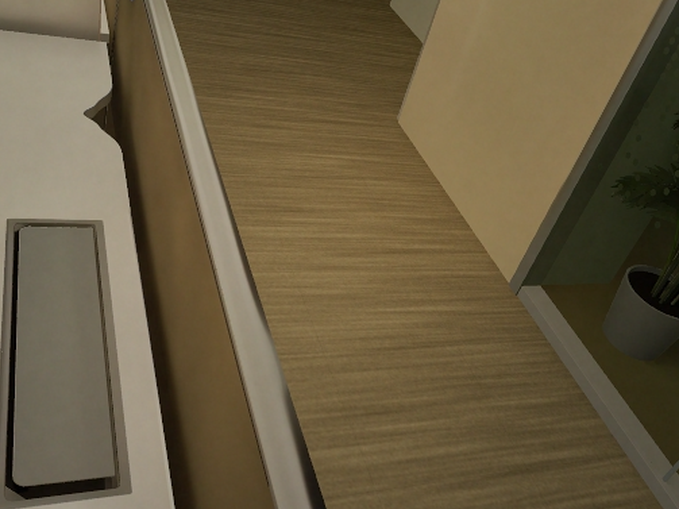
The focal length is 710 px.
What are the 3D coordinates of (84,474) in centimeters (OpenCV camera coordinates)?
(-28.9, 24.9, 80.8)

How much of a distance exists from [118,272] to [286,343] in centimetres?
121.6

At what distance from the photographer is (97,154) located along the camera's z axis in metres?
1.299

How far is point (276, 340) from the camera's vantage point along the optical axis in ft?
7.381

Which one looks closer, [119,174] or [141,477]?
[141,477]

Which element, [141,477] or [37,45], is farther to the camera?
[37,45]

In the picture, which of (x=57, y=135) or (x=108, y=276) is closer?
(x=108, y=276)

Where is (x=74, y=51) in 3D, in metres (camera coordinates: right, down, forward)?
(-0.594, -0.454, 1.580)

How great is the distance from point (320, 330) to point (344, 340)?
0.088 m

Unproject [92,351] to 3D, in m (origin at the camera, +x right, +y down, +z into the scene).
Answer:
(-0.329, 0.129, 0.945)

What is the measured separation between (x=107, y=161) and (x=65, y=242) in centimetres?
24.9

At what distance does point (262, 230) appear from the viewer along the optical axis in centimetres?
267.9

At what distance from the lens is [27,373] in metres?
0.891

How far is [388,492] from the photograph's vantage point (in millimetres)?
1924

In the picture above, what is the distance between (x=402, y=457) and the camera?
2029 millimetres

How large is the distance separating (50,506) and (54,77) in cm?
99.0

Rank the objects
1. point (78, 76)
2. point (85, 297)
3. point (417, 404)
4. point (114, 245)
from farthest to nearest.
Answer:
point (417, 404)
point (78, 76)
point (114, 245)
point (85, 297)

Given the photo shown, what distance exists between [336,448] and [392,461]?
0.531 ft

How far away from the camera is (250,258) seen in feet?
8.302

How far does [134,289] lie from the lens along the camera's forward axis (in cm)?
105.7

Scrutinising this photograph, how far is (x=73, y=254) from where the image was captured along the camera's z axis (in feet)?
3.534

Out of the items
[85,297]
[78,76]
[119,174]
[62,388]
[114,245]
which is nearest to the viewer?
[62,388]

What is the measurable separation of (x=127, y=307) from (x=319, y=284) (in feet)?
4.966
